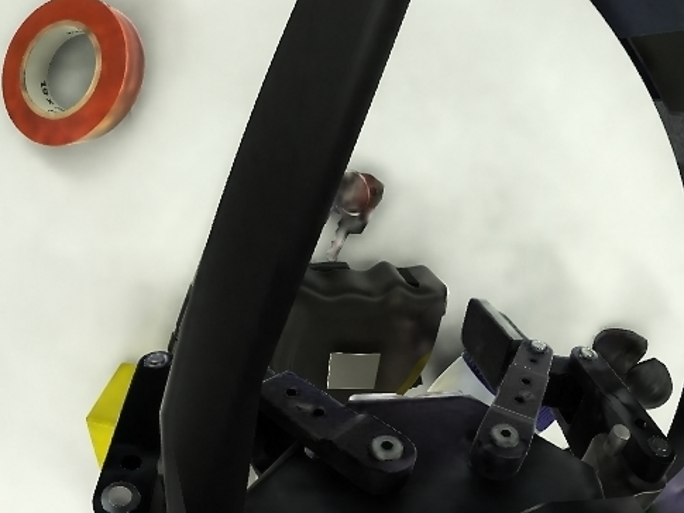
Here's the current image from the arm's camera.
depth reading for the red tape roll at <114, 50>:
5 in
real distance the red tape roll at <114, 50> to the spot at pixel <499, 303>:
8 in
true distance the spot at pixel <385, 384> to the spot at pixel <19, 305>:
8 in
